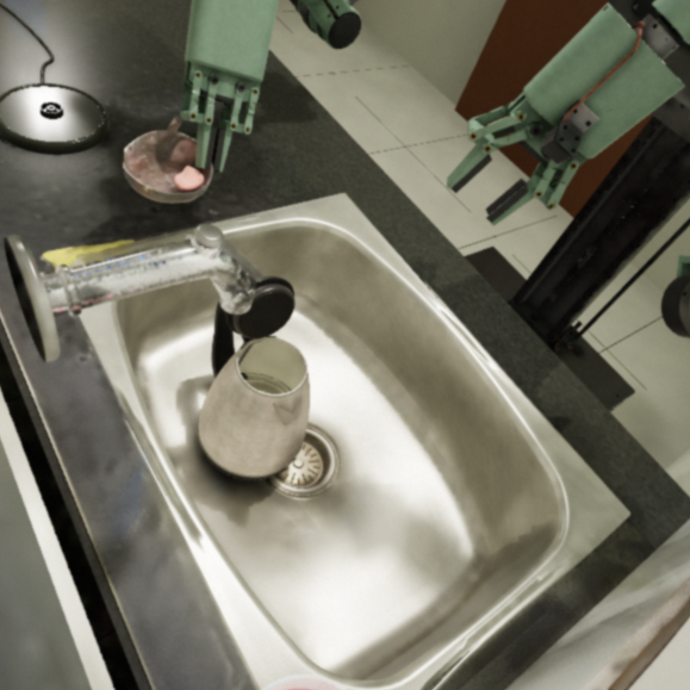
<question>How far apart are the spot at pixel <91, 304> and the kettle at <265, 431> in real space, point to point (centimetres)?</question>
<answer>Measured point to point, the spot at pixel <91, 304> and the kettle at <265, 431> are 40.5 centimetres apart.</answer>
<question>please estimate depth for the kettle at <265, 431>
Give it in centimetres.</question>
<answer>The photo places the kettle at <265, 431> at a depth of 70.3 centimetres.</answer>
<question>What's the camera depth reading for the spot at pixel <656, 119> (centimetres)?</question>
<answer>From the viewpoint of this photo, the spot at pixel <656, 119> is 105.3 centimetres away.</answer>
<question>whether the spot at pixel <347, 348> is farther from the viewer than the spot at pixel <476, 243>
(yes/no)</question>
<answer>No.</answer>
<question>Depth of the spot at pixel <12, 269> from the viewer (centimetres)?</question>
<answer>The distance from the camera to the spot at pixel <12, 269> is 31.3 centimetres.</answer>
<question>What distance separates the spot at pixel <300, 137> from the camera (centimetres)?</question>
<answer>From the viewpoint of this photo, the spot at pixel <300, 137> is 99.4 centimetres away.</answer>
